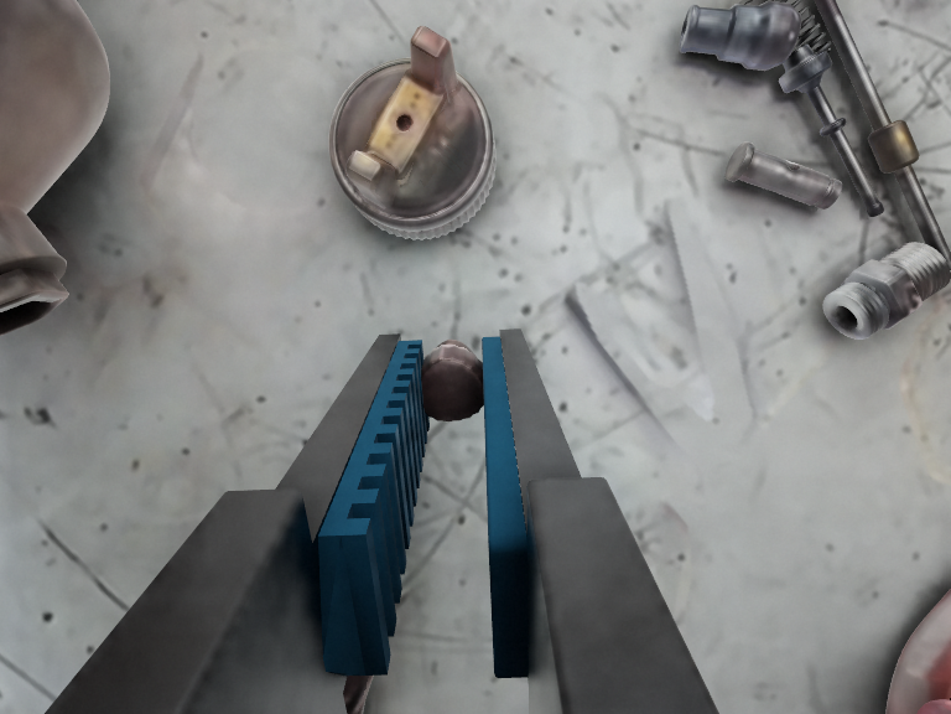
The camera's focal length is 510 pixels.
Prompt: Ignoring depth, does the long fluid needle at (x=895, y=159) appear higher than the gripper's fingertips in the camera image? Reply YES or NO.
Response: YES.

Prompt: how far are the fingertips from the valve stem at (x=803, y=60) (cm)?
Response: roughly 11.0 cm

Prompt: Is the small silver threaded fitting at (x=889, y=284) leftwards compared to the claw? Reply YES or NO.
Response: NO

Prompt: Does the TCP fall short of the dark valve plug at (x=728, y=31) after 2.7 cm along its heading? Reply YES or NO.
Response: YES

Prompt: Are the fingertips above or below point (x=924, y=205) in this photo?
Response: The fingertips appear below point (x=924, y=205) in the photo.

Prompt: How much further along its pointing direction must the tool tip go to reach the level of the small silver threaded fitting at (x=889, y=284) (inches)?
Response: 1.2 in along the approach axis.

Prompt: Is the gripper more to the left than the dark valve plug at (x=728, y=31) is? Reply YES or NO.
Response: YES

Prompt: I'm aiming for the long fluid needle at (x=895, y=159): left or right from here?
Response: The long fluid needle at (x=895, y=159)? right.

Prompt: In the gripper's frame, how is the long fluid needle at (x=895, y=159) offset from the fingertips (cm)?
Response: It's 10.2 cm right, 3.5 cm up and 4.8 cm forward.

